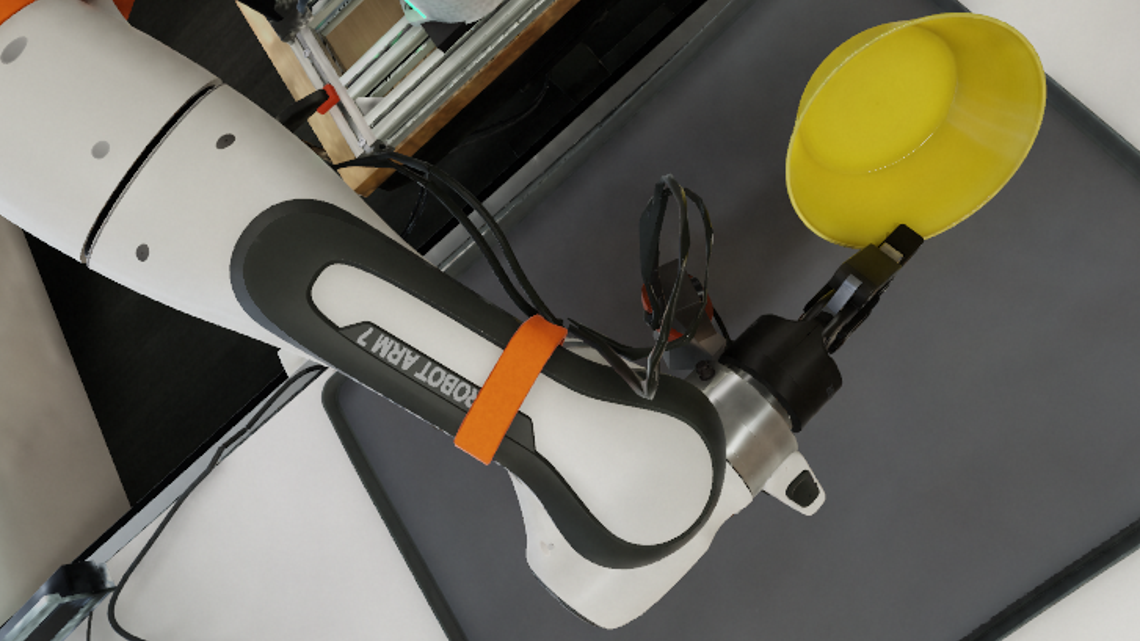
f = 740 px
How wide must the gripper open to fit around the yellow bowl?
172 millimetres
Checking: how far is the yellow bowl from my camera right now?
583 millimetres
